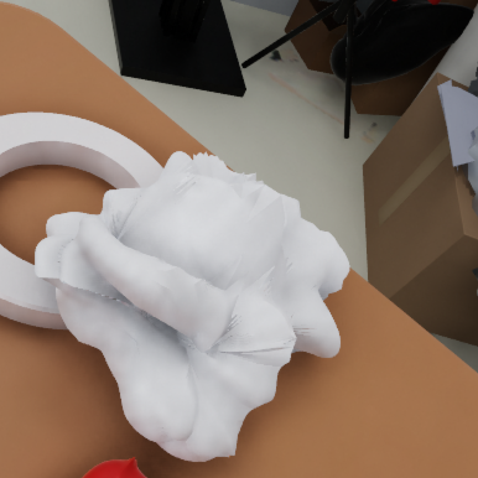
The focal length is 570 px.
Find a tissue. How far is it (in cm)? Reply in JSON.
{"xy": [207, 243], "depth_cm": 15.1}
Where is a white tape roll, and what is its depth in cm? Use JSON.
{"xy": [109, 149], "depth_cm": 20.2}
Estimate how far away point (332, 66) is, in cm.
145.2
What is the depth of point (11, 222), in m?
0.186
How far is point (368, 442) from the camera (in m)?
0.204
